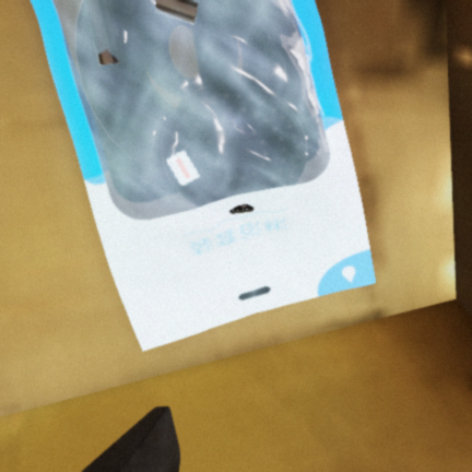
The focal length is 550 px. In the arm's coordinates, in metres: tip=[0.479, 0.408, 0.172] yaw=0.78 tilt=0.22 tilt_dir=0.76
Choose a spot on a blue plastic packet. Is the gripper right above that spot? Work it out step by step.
Blue plastic packet: pixel (183, 231)
Going straight down, the gripper lands at: (226, 133)
Error right in the image ≈ -0.034 m
Error up in the image ≈ -0.057 m
Image right, in the arm's axes = (cos(yaw), sin(yaw)) = (cos(0.78), sin(0.78)) = (0.711, 0.703)
Image up, in the arm's axes = (-sin(yaw), cos(yaw)) = (-0.703, 0.711)
Move = error right × image right + error up × image up = -0.034 × (0.711, 0.703) + (-0.057) × (-0.703, 0.711) = (0.016, -0.064) m
Goal = tip + move = (0.479, 0.408) + (0.016, -0.064) = (0.495, 0.344) m
Length of the move = √(0.016² + (-0.064)²) = 0.066 m
Lined up (within 0.02 m)? 0.066 ≥ 0.02, so no
